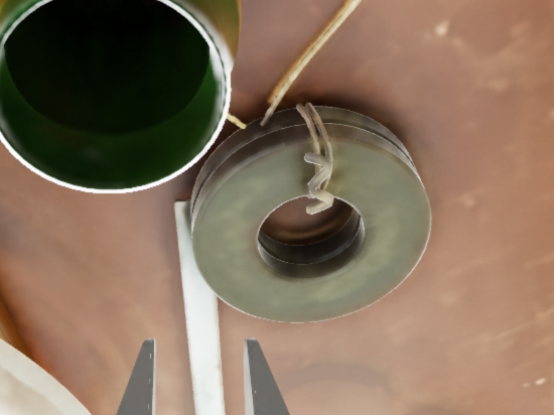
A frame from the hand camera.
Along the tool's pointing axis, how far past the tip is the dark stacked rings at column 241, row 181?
0.087m more.
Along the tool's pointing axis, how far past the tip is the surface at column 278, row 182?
0.087m more.
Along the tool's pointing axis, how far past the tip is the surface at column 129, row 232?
0.101m more.
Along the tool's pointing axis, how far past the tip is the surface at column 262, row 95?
0.106m more.
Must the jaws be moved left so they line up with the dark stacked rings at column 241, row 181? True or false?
false
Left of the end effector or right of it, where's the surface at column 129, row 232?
Easy: left.
